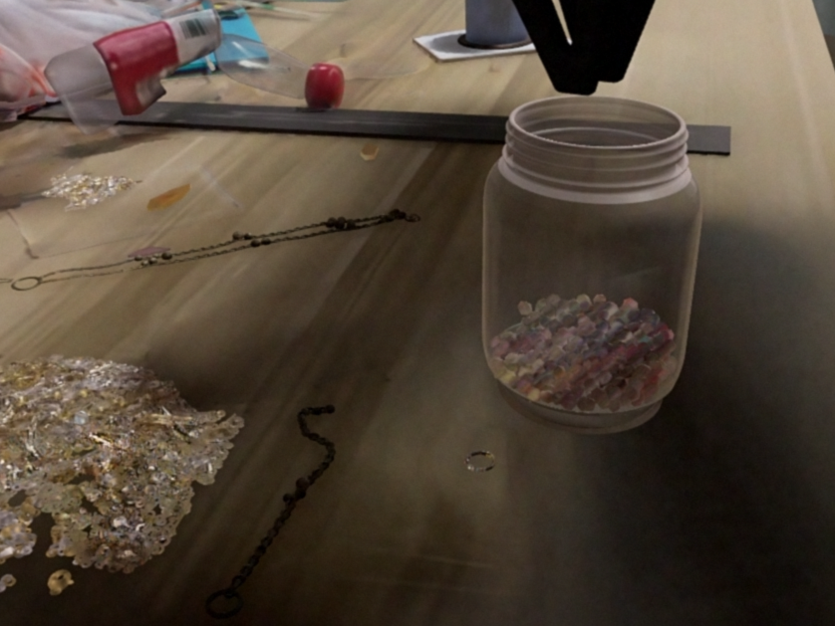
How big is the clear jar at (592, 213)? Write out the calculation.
Physical span: about 13.0 cm
Endpoints: (589, 433), (594, 95)
Span in the image = sqrt((594 - 589)^2 + (433 - 95)^2) = 338 px
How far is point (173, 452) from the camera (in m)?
0.403
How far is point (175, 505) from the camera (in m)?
0.376
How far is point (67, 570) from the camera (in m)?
0.351
